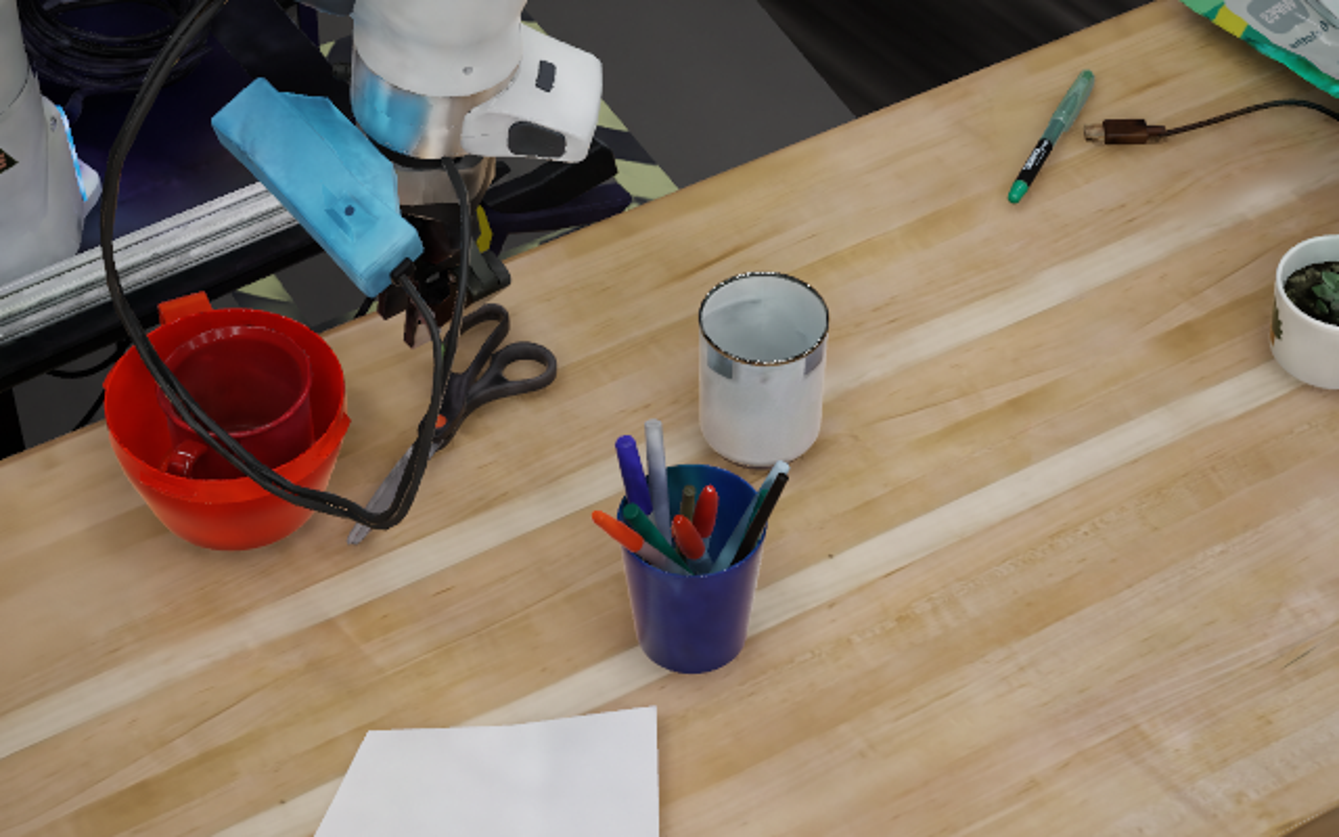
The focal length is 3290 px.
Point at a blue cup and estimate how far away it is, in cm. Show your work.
Pixel: (687, 641)
Endpoints: (632, 613), (754, 595)
Span in pixels = √((754 - 632)² + (613 - 595)²) = 123 px
Physical span ≈ 6.9 cm
Depth = focal length · physical span / span in pixels = 3290 · 6.9 / 123 = 184.6 cm
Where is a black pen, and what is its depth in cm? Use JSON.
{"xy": [760, 526], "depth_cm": 174.8}
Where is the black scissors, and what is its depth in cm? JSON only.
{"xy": [490, 386], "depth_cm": 195.8}
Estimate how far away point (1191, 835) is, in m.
1.748
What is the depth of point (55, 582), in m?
1.870
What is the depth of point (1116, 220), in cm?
207.0
